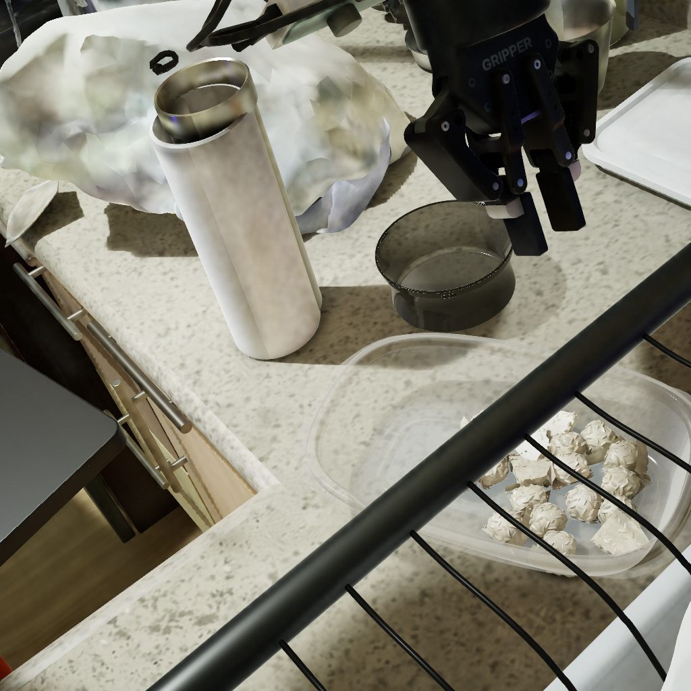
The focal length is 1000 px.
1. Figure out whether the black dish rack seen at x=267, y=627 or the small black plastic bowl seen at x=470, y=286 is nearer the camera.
the black dish rack
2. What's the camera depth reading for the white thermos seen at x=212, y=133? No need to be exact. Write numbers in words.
sixty-seven centimetres
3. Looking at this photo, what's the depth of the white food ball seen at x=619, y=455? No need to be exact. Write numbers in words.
sixty-four centimetres
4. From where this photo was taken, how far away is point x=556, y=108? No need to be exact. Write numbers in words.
fifty-six centimetres
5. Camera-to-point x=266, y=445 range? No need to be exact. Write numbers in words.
seventy-three centimetres
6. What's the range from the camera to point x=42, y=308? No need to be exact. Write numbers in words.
one hundred forty-five centimetres
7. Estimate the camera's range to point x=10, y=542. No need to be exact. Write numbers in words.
seventy-four centimetres
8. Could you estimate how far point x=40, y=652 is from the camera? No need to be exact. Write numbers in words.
sixty-five centimetres
